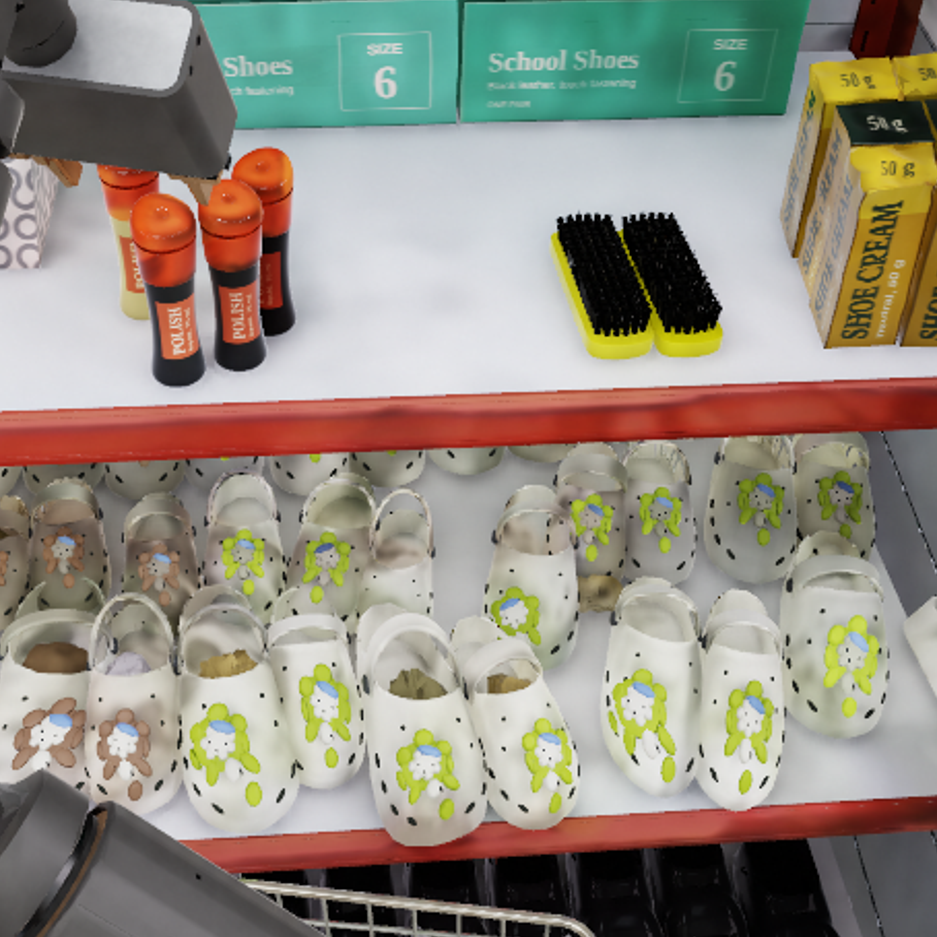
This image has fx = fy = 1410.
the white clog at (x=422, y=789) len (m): 0.206
